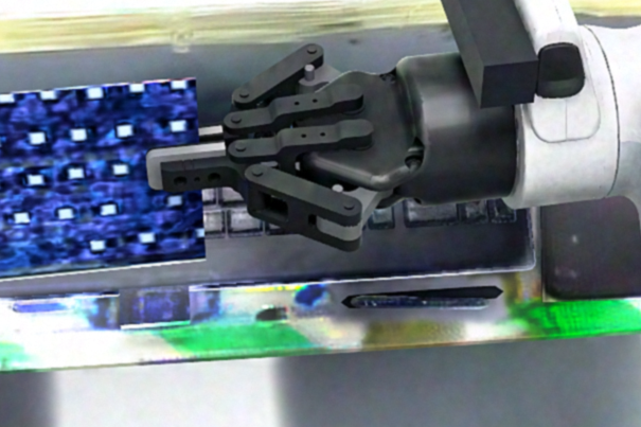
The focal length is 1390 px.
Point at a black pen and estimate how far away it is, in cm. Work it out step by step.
Pixel: (472, 297)
Edge pixels: (346, 297), (497, 297)
Apparent span = 497 - 346 = 151 px
True span ≈ 9.9 cm
Distance = focal length × true span / apparent span = 1390 × 9.9 / 151 = 91.1 cm
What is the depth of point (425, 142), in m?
0.65
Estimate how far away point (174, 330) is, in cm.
87.2
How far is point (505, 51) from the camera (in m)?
0.62
